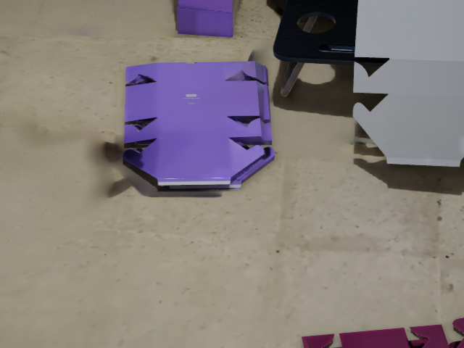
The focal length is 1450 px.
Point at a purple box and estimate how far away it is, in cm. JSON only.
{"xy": [210, 27], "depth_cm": 361.5}
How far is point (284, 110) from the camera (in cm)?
340.6
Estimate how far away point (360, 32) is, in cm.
312.8
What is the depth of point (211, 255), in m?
3.026
